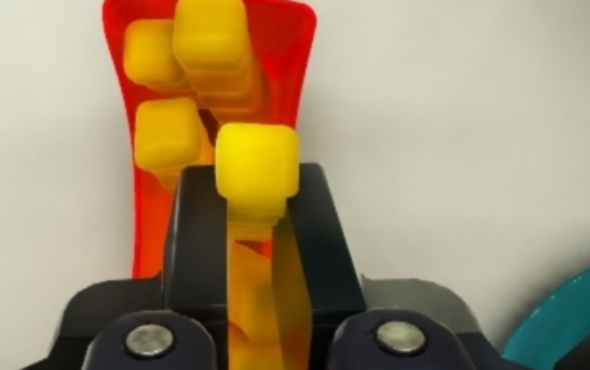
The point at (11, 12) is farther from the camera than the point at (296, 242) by 96 mm.
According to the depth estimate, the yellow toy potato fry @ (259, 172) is 92 mm from the camera.
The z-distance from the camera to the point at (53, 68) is 180 mm.
